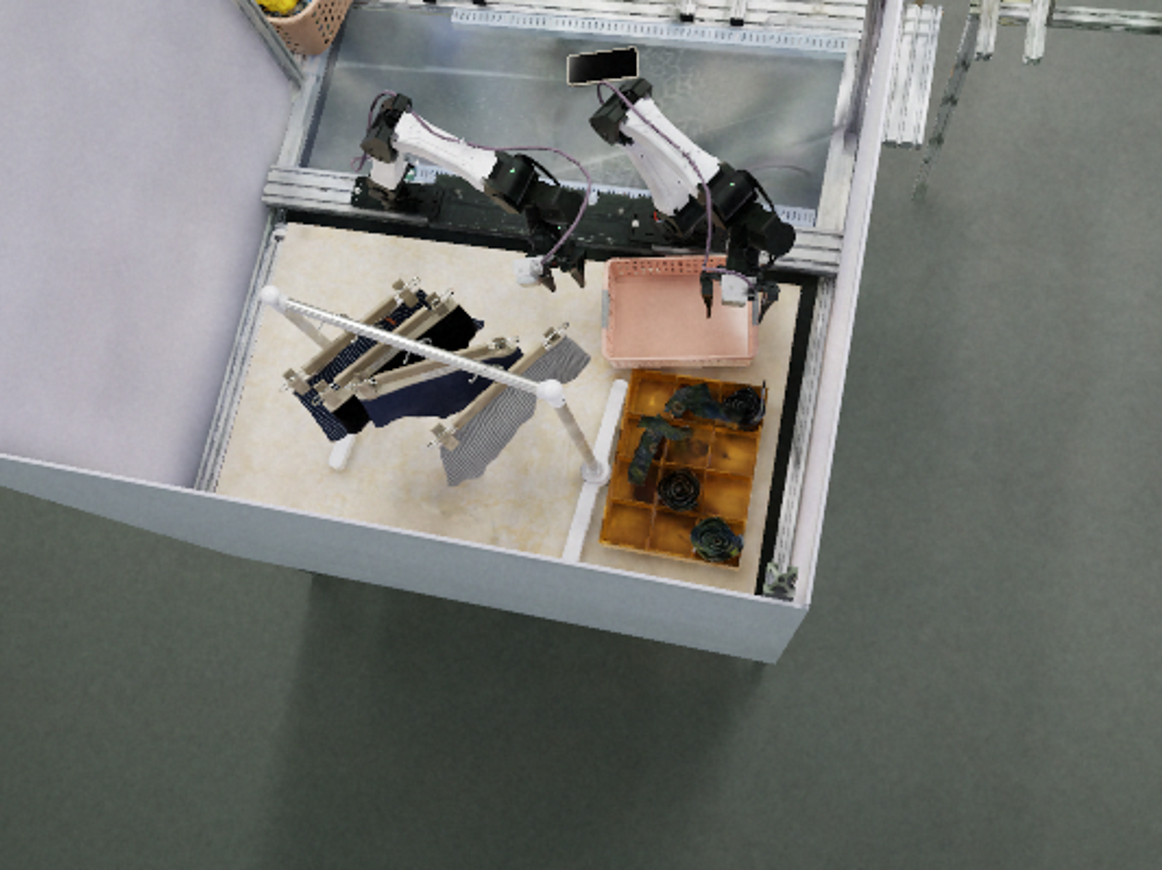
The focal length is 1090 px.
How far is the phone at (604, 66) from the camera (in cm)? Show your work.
Real size ~ 15.6 cm
Edge pixels: (567, 71), (638, 62)
Size in pixels = sqrt((638 - 567)**2 + (71 - 62)**2) = 72 px
Distance = focal length * real size / size in pixels = 1090 * 15.6 / 72 = 236.2 cm
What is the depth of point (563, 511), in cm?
211.0
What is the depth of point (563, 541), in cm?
209.6
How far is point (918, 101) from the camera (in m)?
2.202
